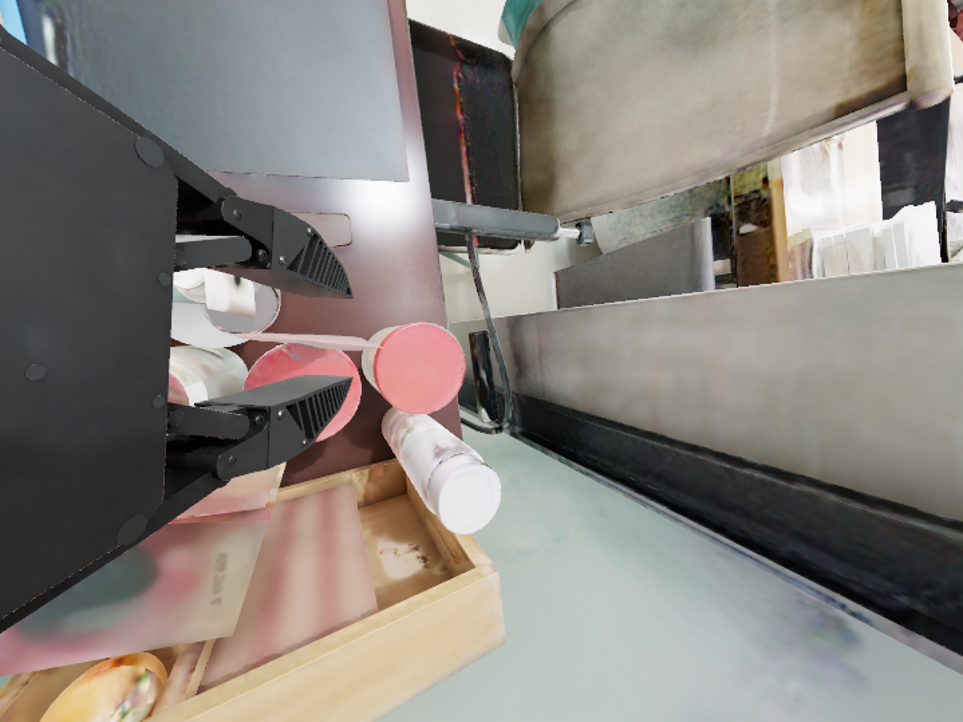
Considering the tall white bottle seen at column 414, row 438 and the spot at pixel column 139, row 8, the one nearest the gripper tips turns out to be the tall white bottle seen at column 414, row 438.
The spot at pixel column 792, row 568 appears at a camera distance of 25.8 cm.
The arm brings its fingertips to the spot at pixel column 687, row 410 by translating the gripper 30.2 cm to the right, 8.3 cm down and 21.7 cm forward.
